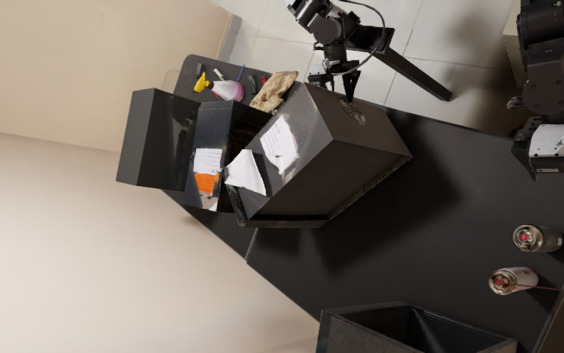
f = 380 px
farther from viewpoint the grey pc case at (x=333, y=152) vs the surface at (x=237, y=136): the surface at (x=237, y=136)
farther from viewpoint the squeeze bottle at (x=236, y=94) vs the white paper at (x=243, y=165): the squeeze bottle
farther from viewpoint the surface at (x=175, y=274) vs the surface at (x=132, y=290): the surface at (x=175, y=274)
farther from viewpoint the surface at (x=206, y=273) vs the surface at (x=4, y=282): the surface at (x=206, y=273)
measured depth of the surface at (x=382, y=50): 1.19m
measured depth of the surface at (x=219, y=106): 1.14m
